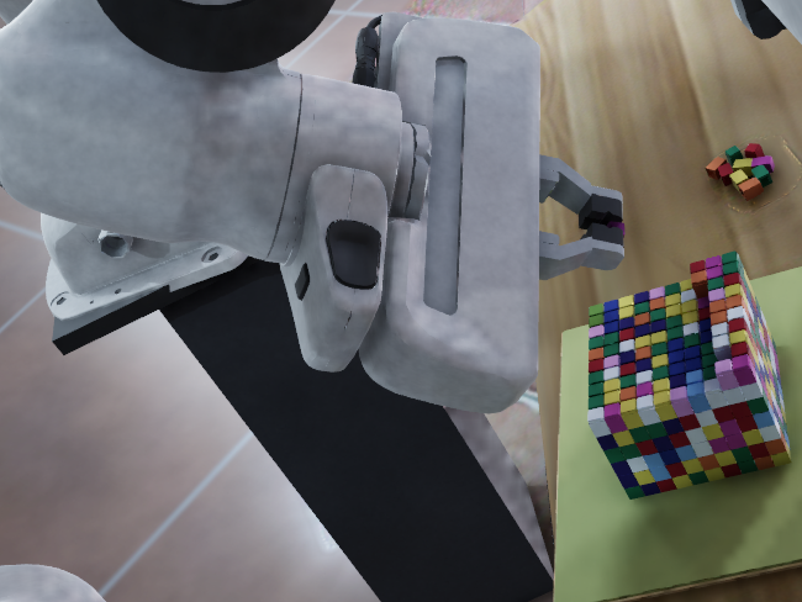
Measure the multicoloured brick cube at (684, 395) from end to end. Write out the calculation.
True span ≈ 9.8 cm
Endpoints: (659, 287), (704, 482)
Apparent span = √((704 − 659)² + (482 − 287)²) = 200 px
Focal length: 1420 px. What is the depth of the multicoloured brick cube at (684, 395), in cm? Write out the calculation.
Depth = focal length × true span / apparent span = 1420 × 9.8 / 200 = 69.6 cm
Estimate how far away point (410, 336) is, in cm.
60.5
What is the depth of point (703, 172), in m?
0.866
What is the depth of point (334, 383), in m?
1.101
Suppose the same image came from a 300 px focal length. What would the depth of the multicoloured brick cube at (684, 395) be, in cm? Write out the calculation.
Depth = focal length × true span / apparent span = 300 × 9.8 / 200 = 14.7 cm
